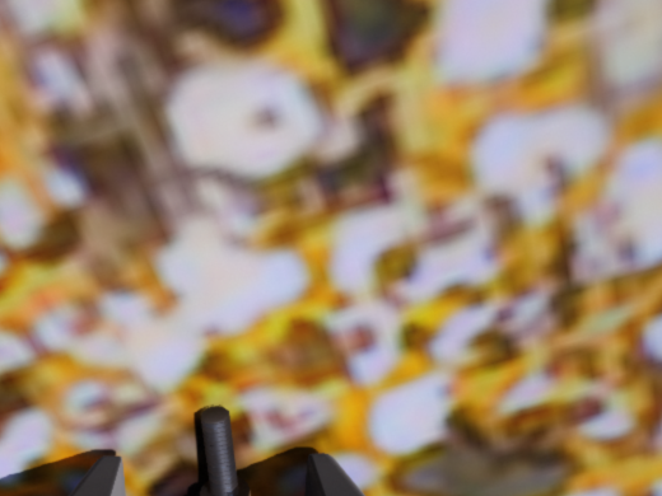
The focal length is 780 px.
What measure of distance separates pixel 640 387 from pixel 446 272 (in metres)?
0.033

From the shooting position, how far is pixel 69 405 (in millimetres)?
101

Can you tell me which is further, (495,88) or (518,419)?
(518,419)

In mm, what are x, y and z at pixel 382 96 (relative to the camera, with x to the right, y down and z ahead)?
(5, -16, 86)

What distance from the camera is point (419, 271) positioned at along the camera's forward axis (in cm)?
9.7

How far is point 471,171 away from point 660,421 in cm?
4.8

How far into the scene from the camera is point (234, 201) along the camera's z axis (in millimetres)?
90

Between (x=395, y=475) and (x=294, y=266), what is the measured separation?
1.48 inches

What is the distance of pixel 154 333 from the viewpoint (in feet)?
0.318

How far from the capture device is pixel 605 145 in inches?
3.64

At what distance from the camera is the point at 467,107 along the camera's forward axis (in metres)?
0.088

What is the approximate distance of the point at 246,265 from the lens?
94 millimetres

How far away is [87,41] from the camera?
7.9 cm

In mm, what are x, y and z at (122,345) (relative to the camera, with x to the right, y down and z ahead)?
(-27, 12, 97)

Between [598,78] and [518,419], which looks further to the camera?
[518,419]

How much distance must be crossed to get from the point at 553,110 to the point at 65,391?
0.068 meters

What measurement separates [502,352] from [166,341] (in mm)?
43

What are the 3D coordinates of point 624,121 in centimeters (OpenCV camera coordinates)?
(3.2, -1.4, 9.1)

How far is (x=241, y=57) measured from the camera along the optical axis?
8.2 centimetres

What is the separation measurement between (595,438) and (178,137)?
0.071 m

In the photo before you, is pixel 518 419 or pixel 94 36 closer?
pixel 94 36
